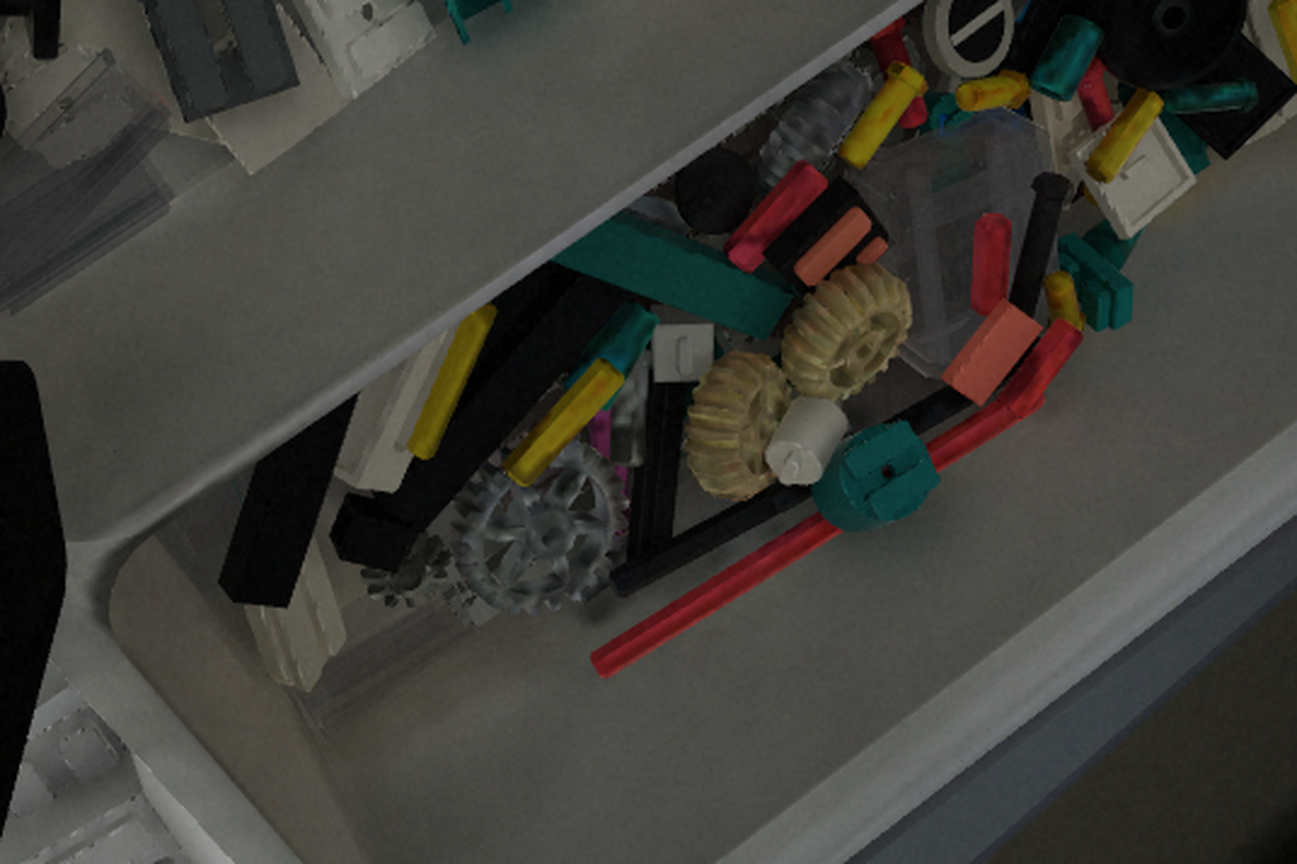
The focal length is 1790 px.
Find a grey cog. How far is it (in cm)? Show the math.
Position in the image: (543, 523)
Edges: (450, 552), (626, 509)
Span in pixels = sqrt((626 - 450)^2 + (552 - 509)^2) = 181 px
True span: about 2.8 cm
Depth = focal length * true span / span in pixels = 1790 * 2.8 / 181 = 27.7 cm
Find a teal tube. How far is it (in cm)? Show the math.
Position in the image: (1056, 78)
Edges: (1047, 96), (1085, 19)
Span in pixels = sqrt((1085 - 1047)^2 + (96 - 19)^2) = 86 px
True span: about 1.3 cm
Depth = focal length * true span / span in pixels = 1790 * 1.3 / 86 = 27.1 cm
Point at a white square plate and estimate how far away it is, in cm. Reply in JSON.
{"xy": [1162, 160], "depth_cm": 28.2}
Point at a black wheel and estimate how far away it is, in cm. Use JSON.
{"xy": [1138, 1], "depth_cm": 27.0}
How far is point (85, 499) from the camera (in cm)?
19.1
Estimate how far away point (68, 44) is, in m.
0.23
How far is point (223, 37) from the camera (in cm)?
23.8
